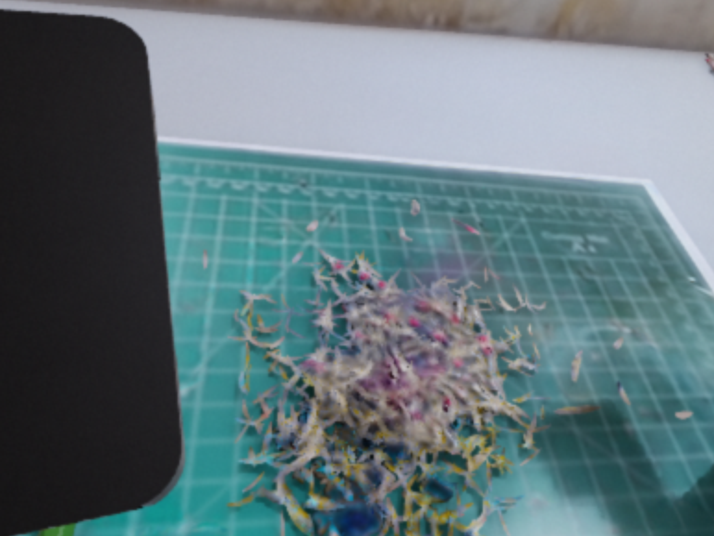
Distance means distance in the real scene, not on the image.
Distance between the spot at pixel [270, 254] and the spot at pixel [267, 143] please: It's about 3.2 inches.
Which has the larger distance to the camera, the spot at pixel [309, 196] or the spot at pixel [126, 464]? My answer is the spot at pixel [309, 196].
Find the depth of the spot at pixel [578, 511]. Estimated at 6.8 inches.
